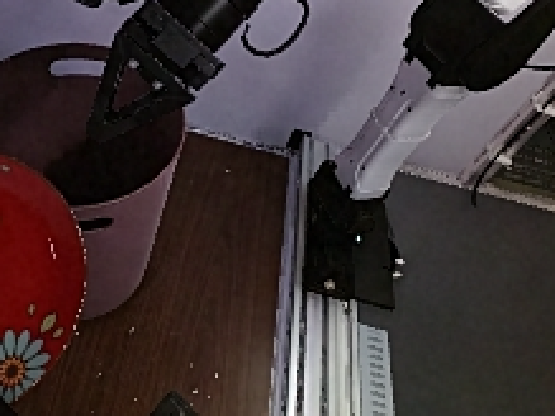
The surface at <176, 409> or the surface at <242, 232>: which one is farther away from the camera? the surface at <242, 232>
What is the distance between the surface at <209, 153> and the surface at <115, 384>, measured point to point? approximately 392 mm
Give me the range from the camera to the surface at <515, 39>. approximately 447 mm
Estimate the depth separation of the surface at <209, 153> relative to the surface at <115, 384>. approximately 237 mm
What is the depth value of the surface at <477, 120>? approximately 859 mm
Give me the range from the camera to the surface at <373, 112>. approximately 579 mm
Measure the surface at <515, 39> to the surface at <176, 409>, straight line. approximately 403 mm
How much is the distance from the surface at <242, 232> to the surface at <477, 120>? approximately 433 mm
